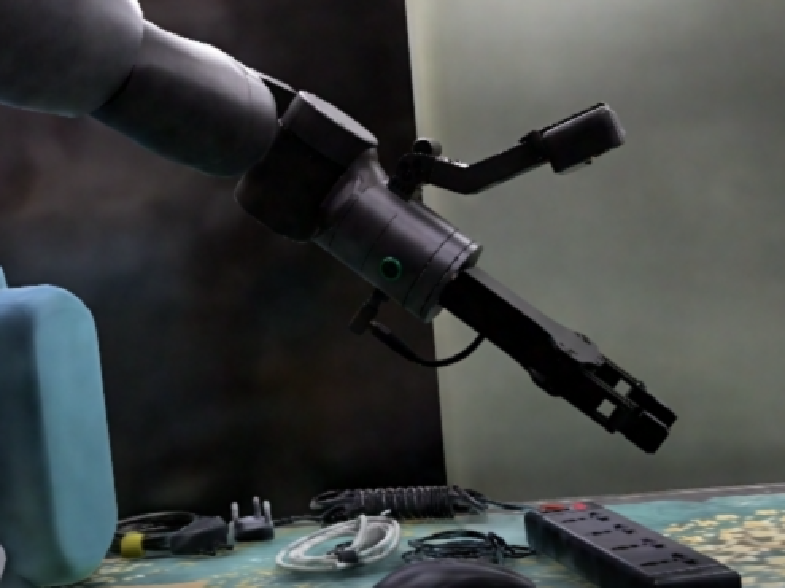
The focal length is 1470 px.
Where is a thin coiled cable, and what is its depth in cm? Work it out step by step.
Position in the image: (480, 549)
Endpoints: (410, 546), (535, 548)
Size in the image = √((535 - 410)² + (548 - 546)²) = 125 px
True size ≈ 8.6 cm
Distance = focal length · true size / size in the image = 1470 · 8.6 / 125 = 101.1 cm
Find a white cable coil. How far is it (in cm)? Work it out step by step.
Position in the image: (342, 555)
Endpoints: (283, 568), (400, 528)
Size in the image = √((400 - 283)² + (568 - 528)²) = 124 px
True size ≈ 9.3 cm
Distance = focal length · true size / size in the image = 1470 · 9.3 / 124 = 110.3 cm
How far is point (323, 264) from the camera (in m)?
1.196
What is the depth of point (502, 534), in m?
1.089
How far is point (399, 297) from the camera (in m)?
0.870
